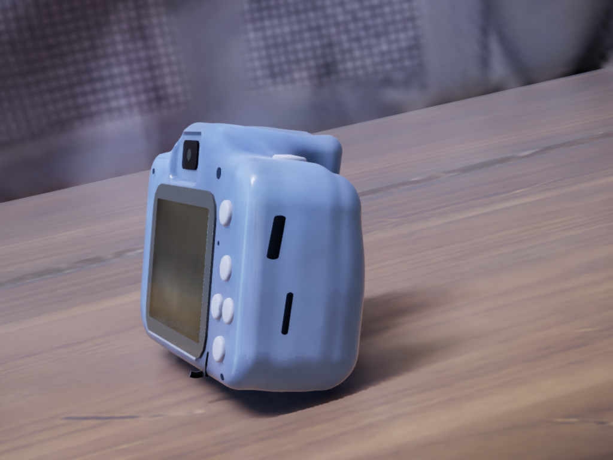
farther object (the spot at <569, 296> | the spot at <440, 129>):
The spot at <440, 129>.
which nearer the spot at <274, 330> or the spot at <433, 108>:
The spot at <274, 330>.
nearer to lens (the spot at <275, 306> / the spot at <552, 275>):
The spot at <275, 306>.
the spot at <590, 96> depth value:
66.9 centimeters.
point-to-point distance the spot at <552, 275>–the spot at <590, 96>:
38.3 centimeters.
